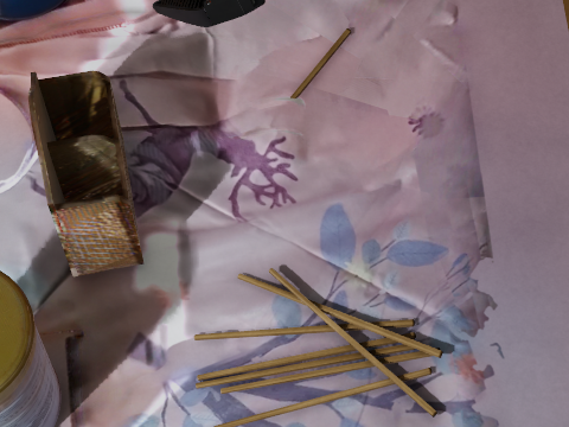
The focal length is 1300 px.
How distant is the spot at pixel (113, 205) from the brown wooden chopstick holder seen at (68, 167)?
roughly 0.3 feet
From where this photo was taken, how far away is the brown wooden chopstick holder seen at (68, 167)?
roughly 4.0 feet
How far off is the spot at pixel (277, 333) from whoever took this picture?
roughly 4.0 feet
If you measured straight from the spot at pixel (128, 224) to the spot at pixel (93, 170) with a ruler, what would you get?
roughly 0.2 feet
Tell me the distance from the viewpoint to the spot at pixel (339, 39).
roughly 4.5 feet
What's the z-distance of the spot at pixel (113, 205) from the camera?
roughly 3.8 feet
